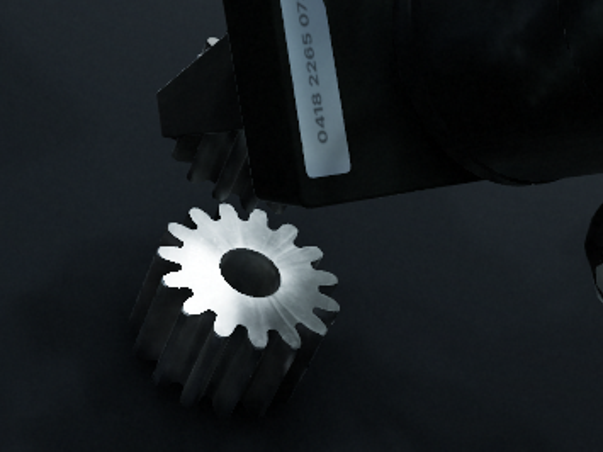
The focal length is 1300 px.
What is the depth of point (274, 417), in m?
0.345
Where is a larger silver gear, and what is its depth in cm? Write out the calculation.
Location: (250, 316)
Opposite edges: (186, 407), (271, 229)
Apparent span = √((271 - 186)² + (407 - 229)²) = 197 px
Real span ≈ 5.3 cm
Distance from the camera = focal length × real span / apparent span = 1300 × 5.3 / 197 = 35.0 cm
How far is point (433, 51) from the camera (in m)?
0.234
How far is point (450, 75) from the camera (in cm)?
23.2
